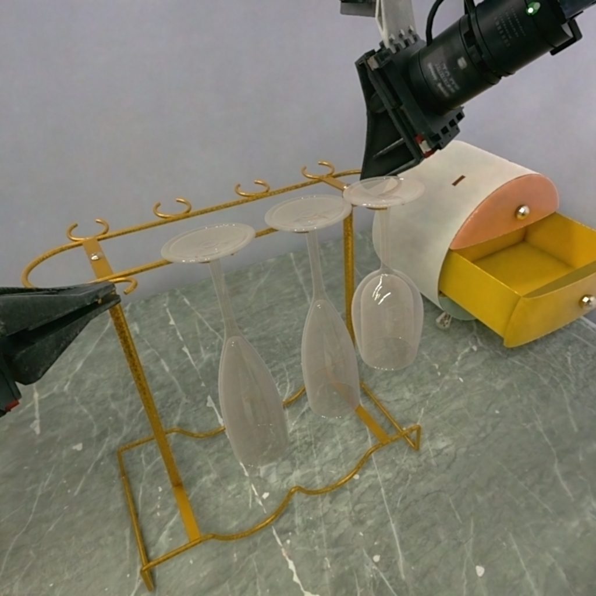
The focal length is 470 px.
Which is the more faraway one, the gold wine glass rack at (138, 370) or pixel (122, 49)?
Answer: pixel (122, 49)
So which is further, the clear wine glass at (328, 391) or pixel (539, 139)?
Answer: pixel (539, 139)
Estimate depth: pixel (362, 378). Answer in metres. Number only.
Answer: 0.696
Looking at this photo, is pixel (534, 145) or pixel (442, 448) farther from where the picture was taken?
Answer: pixel (534, 145)
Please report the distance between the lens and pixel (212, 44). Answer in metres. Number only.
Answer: 0.683
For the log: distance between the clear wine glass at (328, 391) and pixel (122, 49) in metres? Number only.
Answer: 0.539
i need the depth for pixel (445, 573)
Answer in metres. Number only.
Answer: 0.488
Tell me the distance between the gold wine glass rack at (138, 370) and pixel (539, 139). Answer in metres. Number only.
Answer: 0.770
